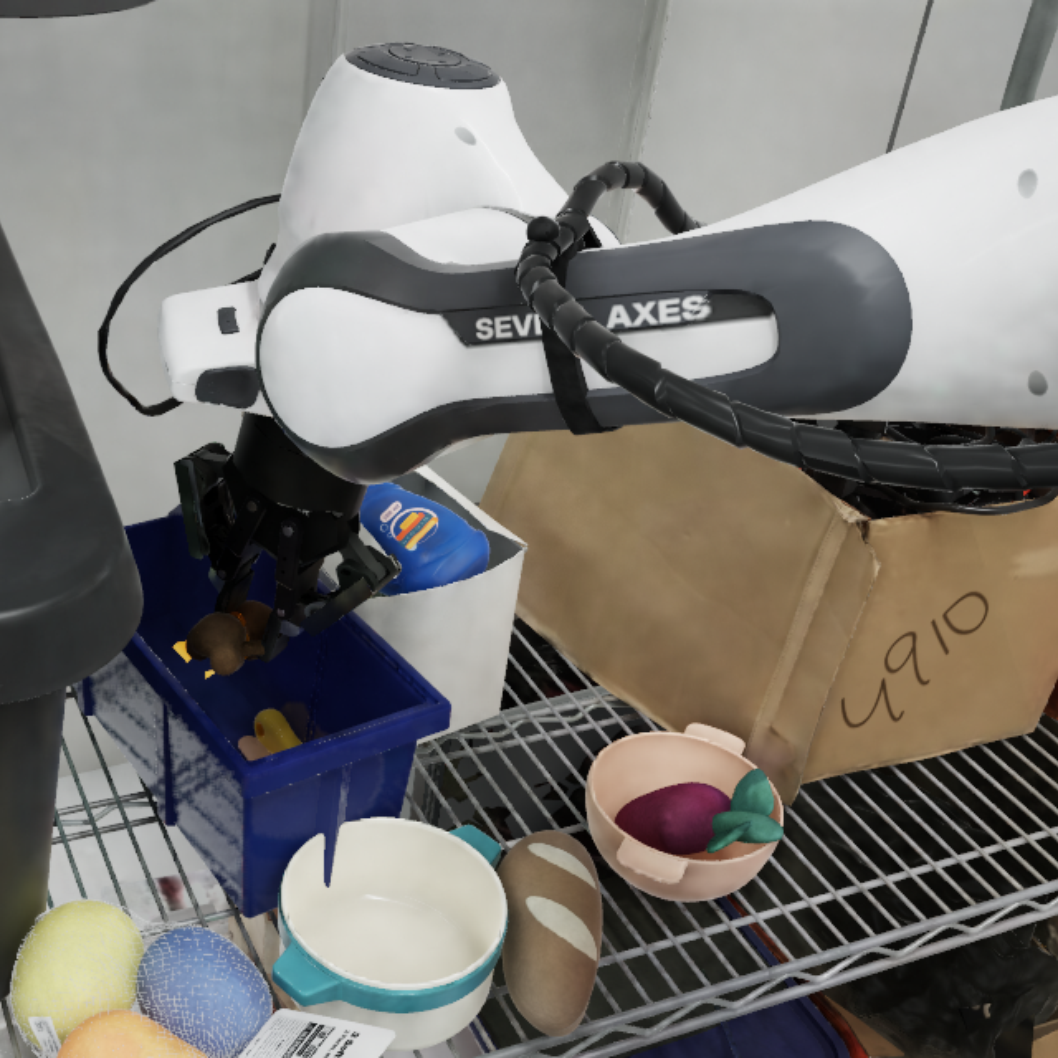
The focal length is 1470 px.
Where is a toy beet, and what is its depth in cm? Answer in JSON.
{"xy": [657, 817], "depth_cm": 89.7}
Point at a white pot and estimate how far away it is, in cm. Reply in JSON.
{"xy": [397, 951], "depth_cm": 84.1}
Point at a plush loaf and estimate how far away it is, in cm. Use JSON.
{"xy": [539, 939], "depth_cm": 78.5}
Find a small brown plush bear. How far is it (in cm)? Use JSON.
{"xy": [204, 643], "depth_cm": 82.6}
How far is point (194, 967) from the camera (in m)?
0.74
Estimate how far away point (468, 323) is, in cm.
51.9
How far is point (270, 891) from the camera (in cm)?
84.0
